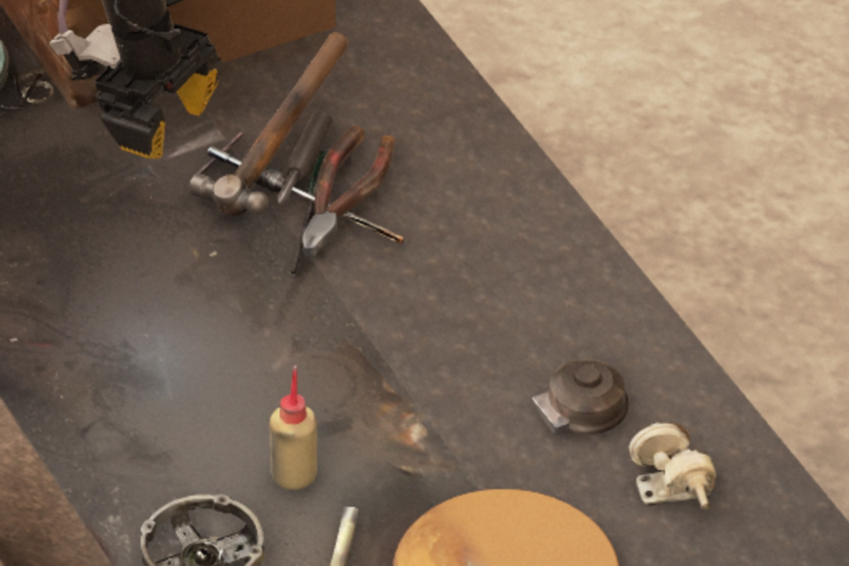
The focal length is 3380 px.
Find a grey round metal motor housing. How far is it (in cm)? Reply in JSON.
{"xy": [224, 554], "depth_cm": 299.3}
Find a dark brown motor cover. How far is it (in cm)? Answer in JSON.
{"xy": [598, 402], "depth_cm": 311.5}
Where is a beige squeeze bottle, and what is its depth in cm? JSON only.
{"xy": [288, 454], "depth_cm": 302.7}
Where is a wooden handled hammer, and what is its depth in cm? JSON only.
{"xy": [227, 191], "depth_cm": 331.0}
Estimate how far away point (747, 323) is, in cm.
391.0
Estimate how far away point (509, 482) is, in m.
3.08
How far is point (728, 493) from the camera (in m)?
3.08
